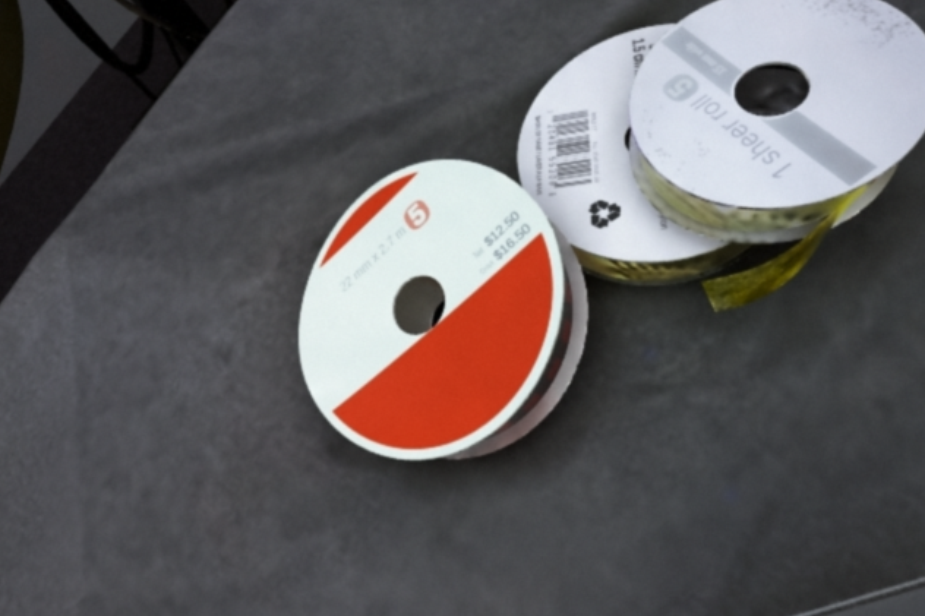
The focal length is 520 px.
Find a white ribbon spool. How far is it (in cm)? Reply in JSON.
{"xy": [688, 113], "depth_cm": 16.0}
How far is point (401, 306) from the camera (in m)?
0.203
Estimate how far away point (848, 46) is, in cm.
15.2
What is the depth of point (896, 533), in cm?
14.6
